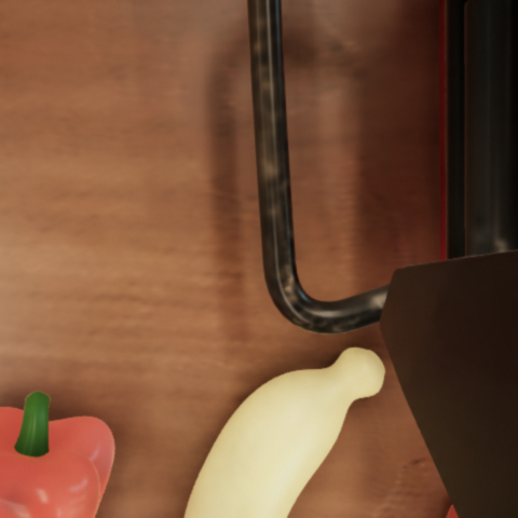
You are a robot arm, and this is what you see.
Distance from the claw tips to the yellow toy banana is estimated at 3.5 inches.
Relative to my fingers, the spot at (378, 257) is on my right.
The arm's lateral step to align the jaws with the spot at (255, 403) is 0.8 inches to the right.
The remaining forward travel before the fingers are even with the spot at (378, 257) is 3.1 inches.
